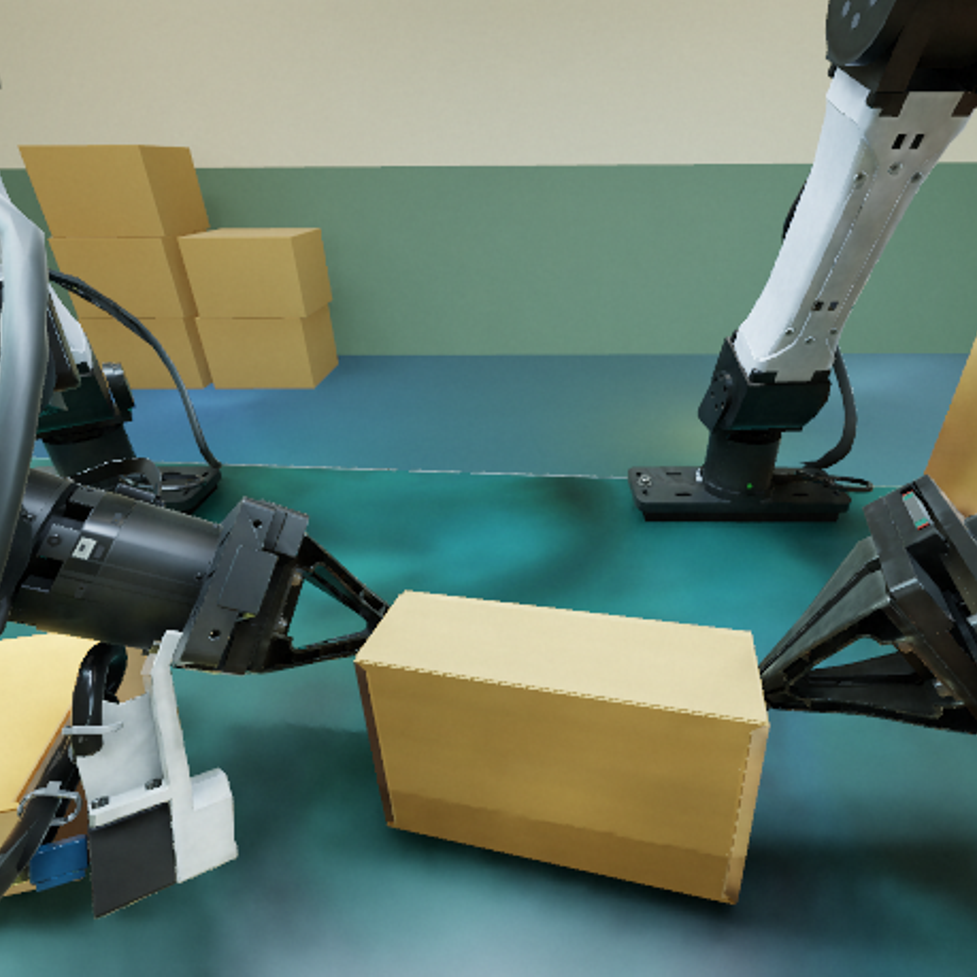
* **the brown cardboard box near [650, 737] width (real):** 118 mm
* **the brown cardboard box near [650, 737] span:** 167 mm
